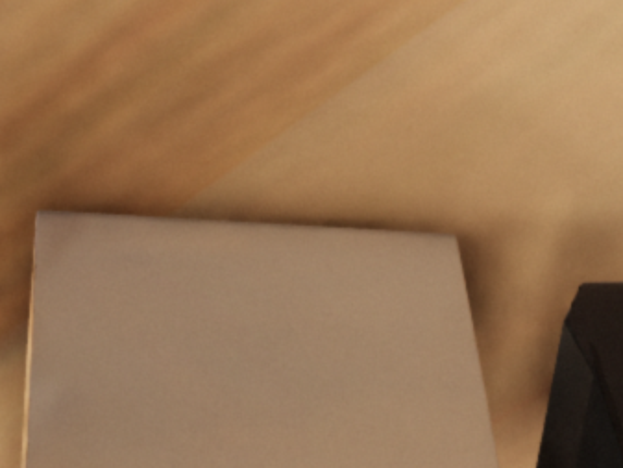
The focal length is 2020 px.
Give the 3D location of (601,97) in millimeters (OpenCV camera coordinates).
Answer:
(19, -9, 132)

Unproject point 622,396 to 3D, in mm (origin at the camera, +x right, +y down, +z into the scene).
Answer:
(18, 10, 121)

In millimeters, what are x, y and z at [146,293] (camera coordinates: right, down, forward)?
(-11, 4, 129)

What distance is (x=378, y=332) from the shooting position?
13.0 centimetres

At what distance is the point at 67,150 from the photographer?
13.2 centimetres

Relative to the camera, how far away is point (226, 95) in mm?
130

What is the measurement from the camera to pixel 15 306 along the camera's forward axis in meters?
0.141

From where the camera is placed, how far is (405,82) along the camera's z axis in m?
0.130

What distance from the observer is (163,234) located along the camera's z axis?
0.134 m

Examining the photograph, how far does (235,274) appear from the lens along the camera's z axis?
0.433 feet

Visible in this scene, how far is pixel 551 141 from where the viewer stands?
135 mm

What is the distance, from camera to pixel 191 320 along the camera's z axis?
0.128 meters
